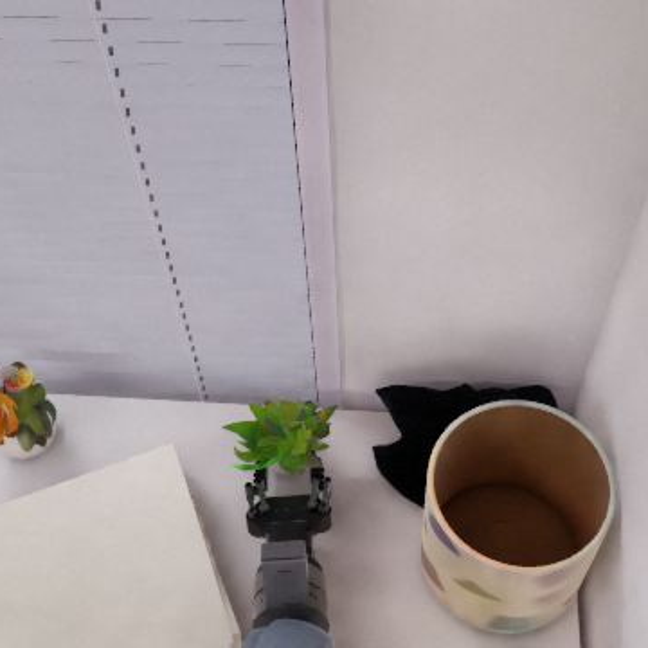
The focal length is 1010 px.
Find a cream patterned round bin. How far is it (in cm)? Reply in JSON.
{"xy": [544, 508], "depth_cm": 115.0}
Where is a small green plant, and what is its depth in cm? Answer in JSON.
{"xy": [272, 438], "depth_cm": 111.0}
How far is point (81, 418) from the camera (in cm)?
123.6
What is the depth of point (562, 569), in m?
0.927
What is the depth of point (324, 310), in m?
1.073
